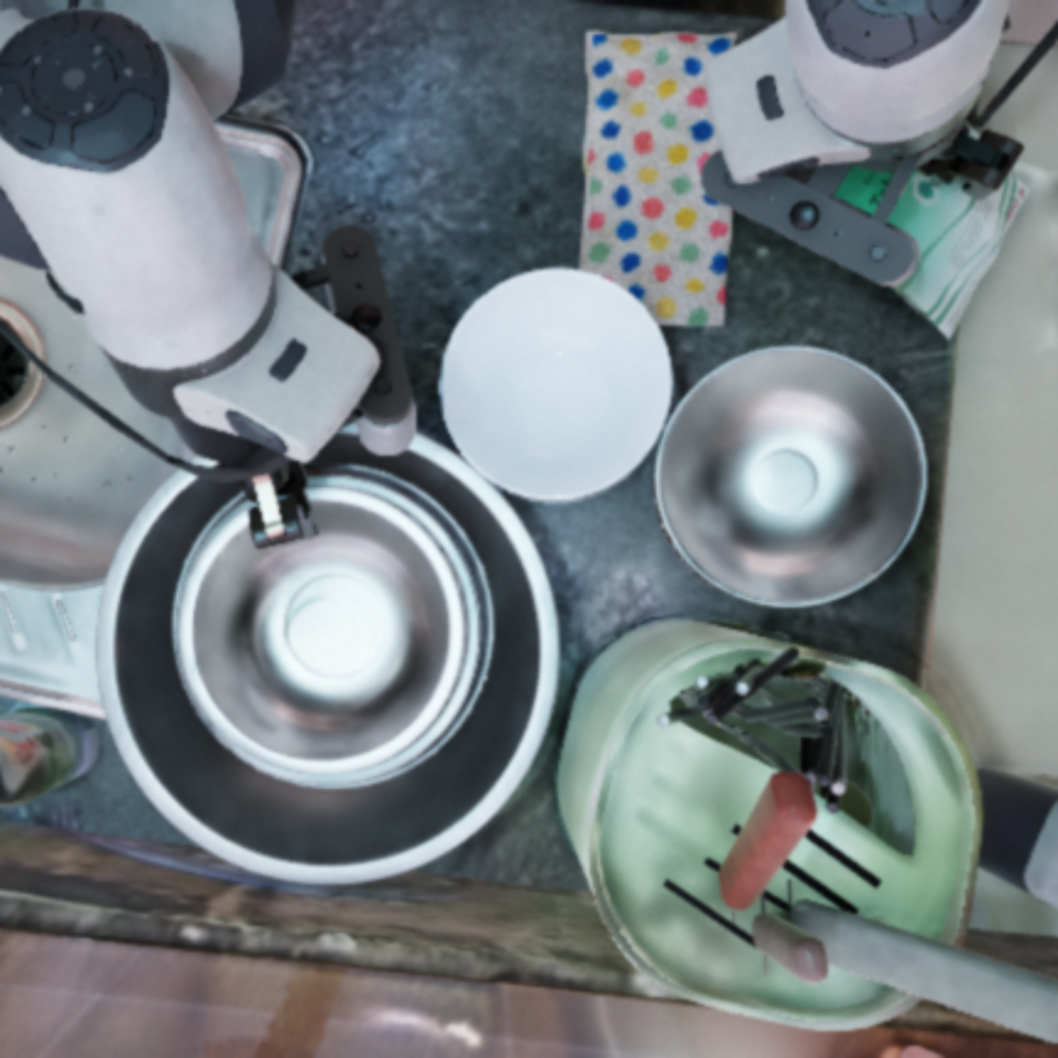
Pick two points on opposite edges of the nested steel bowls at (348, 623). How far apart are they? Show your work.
True size ≈ 17.5 cm
Edge pixels: (183, 672), (459, 591)
Size in the image = √((459 − 183)² + (672 − 591)²) = 288 px
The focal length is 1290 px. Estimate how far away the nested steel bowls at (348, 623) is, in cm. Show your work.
Depth = focal length × true size / size in the image = 1290 × 17.5 / 288 = 78.4 cm
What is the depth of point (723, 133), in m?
0.65
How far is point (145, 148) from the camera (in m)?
0.47
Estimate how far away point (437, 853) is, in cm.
78.2
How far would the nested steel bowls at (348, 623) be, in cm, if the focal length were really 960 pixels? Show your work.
Depth = focal length × true size / size in the image = 960 × 17.5 / 288 = 58.3 cm
